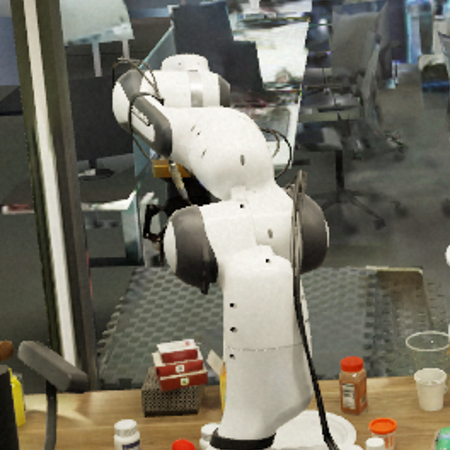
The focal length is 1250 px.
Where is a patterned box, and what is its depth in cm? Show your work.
Location: (179, 401)
Edge pixels: (141, 387), (199, 406)
Size in pixels = sqrt((199 - 141)^2 + (406 - 387)^2) = 61 px
Physical size ≈ 11.9 cm
Distance from the camera = focal length * physical size / size in pixels = 1250 * 11.9 / 61 = 243.9 cm
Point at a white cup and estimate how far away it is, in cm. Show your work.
Location: (426, 391)
Edge pixels: (430, 368), (430, 410)
Size in pixels = 410 - 368 = 42 px
Physical size ≈ 8.3 cm
Distance from the camera = focal length * physical size / size in pixels = 1250 * 8.3 / 42 = 247.0 cm
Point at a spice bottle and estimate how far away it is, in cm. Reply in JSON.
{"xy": [348, 399], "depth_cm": 240.6}
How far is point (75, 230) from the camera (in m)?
2.55
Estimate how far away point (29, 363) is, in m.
1.93
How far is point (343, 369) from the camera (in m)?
2.40
